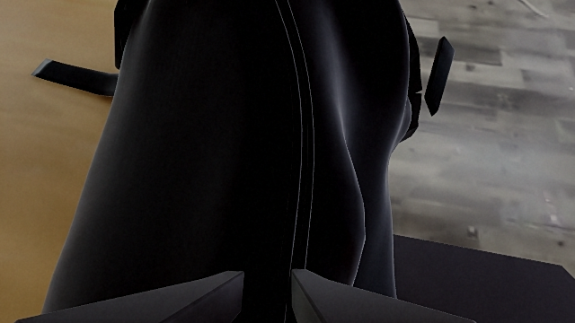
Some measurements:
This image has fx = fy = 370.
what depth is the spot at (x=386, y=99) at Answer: 22.5 cm
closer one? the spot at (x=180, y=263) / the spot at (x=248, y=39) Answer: the spot at (x=180, y=263)
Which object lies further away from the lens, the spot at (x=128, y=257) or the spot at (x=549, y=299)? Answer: the spot at (x=549, y=299)
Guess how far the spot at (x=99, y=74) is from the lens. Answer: 35.1 cm
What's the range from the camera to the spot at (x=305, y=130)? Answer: 12.3 cm
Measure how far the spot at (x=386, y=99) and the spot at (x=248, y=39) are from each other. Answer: 11.4 cm
